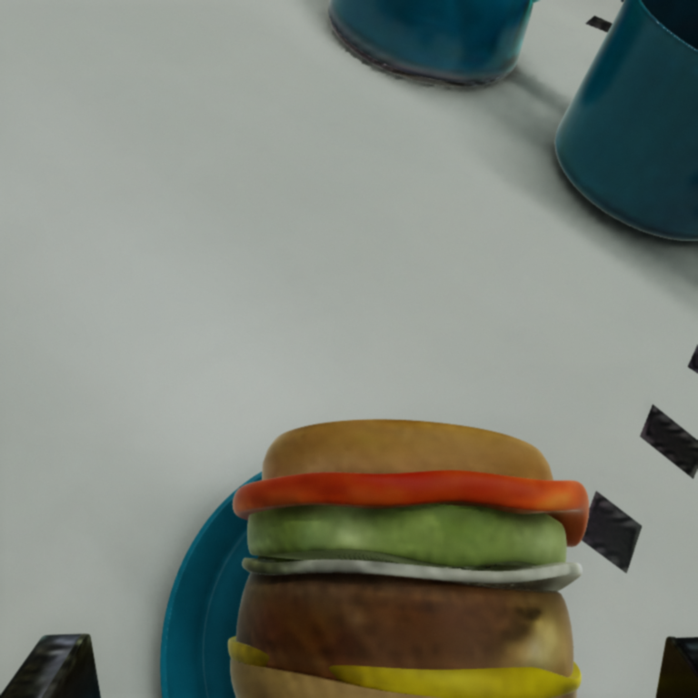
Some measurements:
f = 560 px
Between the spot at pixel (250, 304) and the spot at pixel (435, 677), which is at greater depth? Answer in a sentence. Ranking the spot at pixel (250, 304) and the spot at pixel (435, 677) by depth, the farther comes out as the spot at pixel (250, 304).
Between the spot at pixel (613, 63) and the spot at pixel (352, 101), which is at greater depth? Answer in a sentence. Ranking the spot at pixel (613, 63) and the spot at pixel (352, 101) by depth, the farther comes out as the spot at pixel (352, 101).
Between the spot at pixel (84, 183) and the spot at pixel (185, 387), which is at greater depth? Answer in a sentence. Ranking the spot at pixel (84, 183) and the spot at pixel (185, 387) by depth, the farther comes out as the spot at pixel (84, 183).
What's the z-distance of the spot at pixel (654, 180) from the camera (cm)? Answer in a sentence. Looking through the camera, the spot at pixel (654, 180) is about 25.4 centimeters away.
